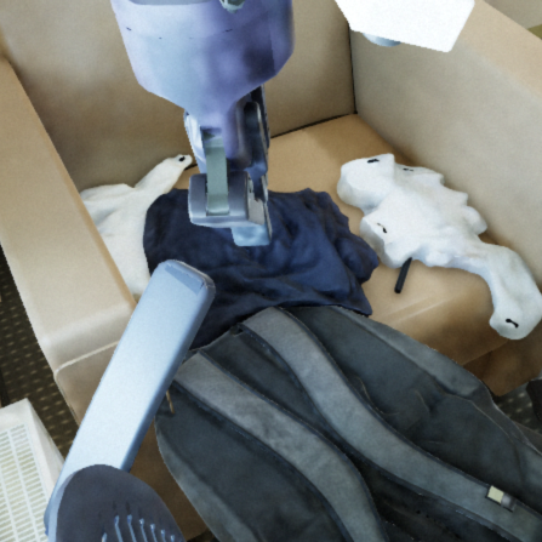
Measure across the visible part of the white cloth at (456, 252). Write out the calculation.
True size ≈ 37.8 cm
Edges: (343, 166), (541, 317)
Apparent size = sqrt((541 - 343)^2 + (317 - 166)^2) = 249 px
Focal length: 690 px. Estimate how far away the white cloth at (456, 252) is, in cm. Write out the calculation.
Distance = focal length * true size / apparent size = 690 * 37.8 / 249 = 104.7 cm
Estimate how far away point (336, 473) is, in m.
0.721
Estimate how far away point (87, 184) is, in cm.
115.0
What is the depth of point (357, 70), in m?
1.249
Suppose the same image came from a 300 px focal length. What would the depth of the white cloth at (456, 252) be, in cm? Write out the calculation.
Distance = focal length * true size / apparent size = 300 * 37.8 / 249 = 45.5 cm
